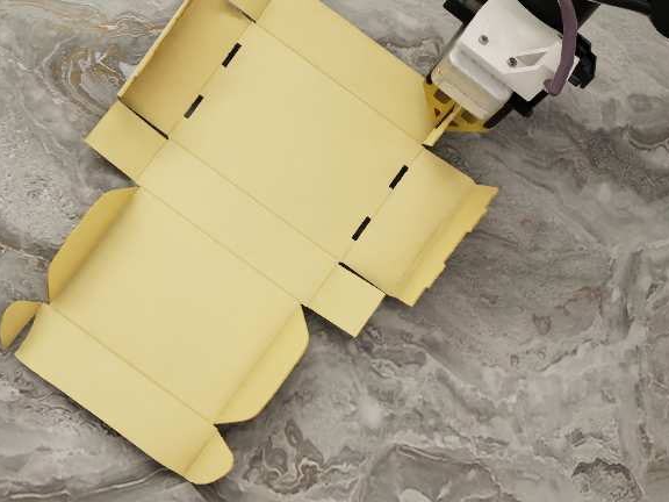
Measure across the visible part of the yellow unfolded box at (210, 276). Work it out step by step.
Physical size ≈ 31.7 cm
Endpoints: (104, 421), (380, 45)
Size in the image = √((380 − 104)² + (421 − 45)²) = 466 px
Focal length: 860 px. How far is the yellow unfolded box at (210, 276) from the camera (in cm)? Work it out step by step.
Depth = focal length × physical size ÷ size in the image = 860 × 31.7 ÷ 466 = 58.5 cm
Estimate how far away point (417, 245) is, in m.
0.60
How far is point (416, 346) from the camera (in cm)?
61.4
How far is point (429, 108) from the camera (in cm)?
57.9
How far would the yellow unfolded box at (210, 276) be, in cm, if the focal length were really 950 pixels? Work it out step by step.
Depth = focal length × physical size ÷ size in the image = 950 × 31.7 ÷ 466 = 64.6 cm
